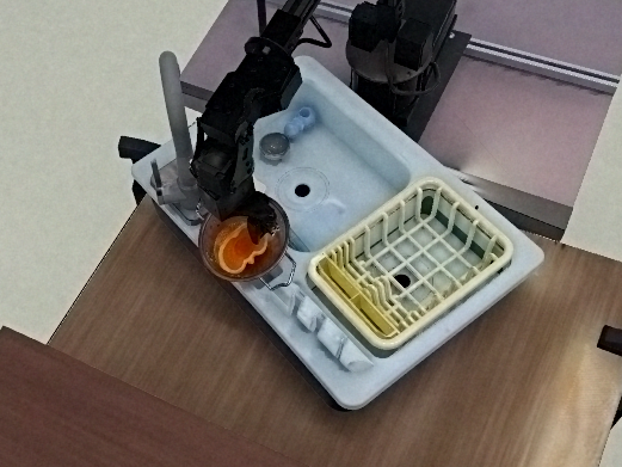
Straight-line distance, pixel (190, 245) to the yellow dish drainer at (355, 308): 219 mm.
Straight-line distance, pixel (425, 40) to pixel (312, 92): 145 mm.
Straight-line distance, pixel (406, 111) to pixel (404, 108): 7 mm.
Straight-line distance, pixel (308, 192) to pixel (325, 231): 75 mm.
